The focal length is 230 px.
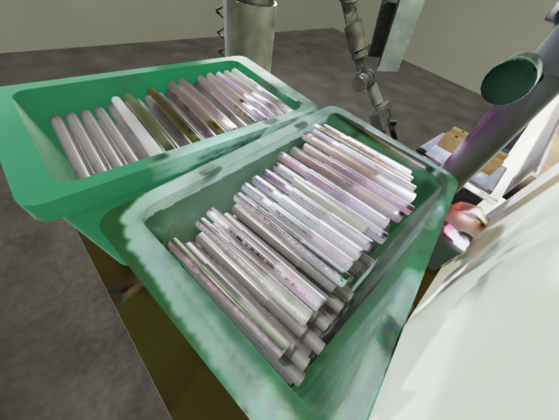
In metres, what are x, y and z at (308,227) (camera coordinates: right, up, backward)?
(0.026, -0.016, -0.208)

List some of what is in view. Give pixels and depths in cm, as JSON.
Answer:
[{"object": "rod", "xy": [305, 287], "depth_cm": 17.8}]

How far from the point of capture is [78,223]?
19.8cm

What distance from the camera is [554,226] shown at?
0.624 ft

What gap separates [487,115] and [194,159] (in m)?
0.293

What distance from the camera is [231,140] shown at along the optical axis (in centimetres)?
24.1

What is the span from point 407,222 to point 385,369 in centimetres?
19.0

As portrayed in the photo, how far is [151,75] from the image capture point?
30.1 centimetres

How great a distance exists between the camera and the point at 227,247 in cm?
19.3

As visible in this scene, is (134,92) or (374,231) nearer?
(374,231)

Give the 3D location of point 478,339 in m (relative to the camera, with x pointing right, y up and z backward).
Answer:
(0.137, -0.089, -0.155)

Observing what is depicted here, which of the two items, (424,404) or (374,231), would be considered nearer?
(424,404)

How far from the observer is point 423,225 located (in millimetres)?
207

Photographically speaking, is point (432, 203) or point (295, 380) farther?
point (432, 203)

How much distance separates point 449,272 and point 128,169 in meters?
0.399

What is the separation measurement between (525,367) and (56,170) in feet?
1.155

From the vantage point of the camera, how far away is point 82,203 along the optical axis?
18.0 cm

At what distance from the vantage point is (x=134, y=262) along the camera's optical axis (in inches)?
5.72
